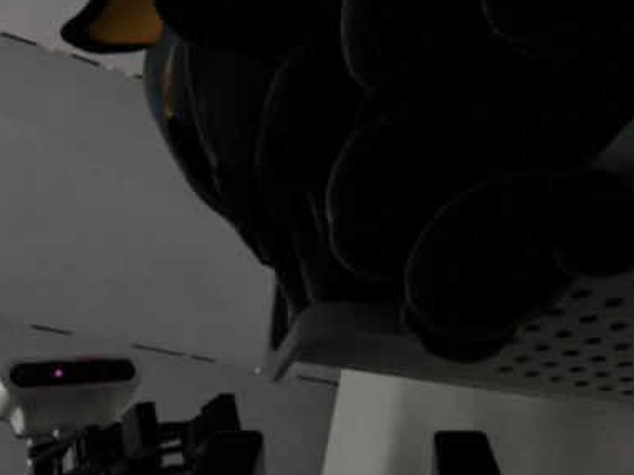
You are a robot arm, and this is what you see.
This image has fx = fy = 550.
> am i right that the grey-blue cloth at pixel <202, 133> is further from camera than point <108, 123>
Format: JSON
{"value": false}
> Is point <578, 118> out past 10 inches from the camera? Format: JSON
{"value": false}
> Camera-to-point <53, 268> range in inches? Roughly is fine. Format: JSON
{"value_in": 33}
